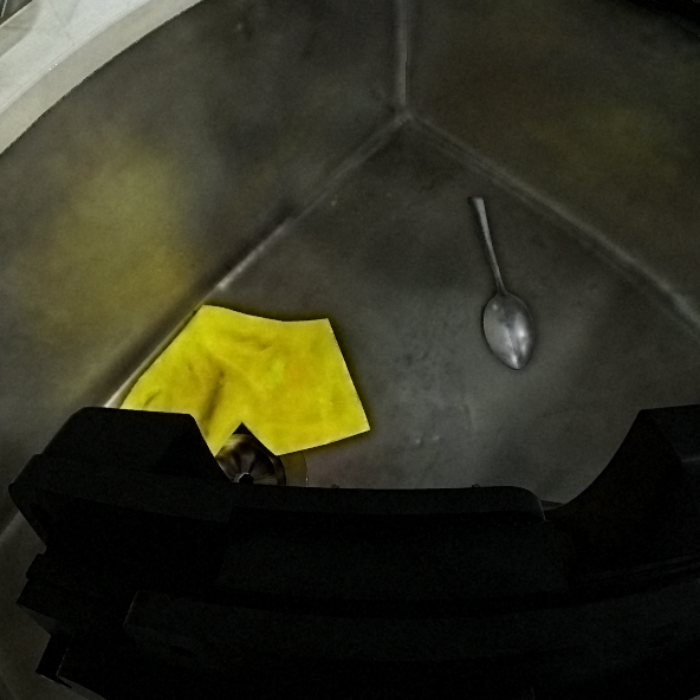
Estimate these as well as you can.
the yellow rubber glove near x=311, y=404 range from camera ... 326 millimetres
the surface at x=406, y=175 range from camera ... 382 millimetres
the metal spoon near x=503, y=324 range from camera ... 322 millimetres
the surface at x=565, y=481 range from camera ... 291 millimetres
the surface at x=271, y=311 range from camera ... 353 millimetres
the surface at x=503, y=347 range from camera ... 321 millimetres
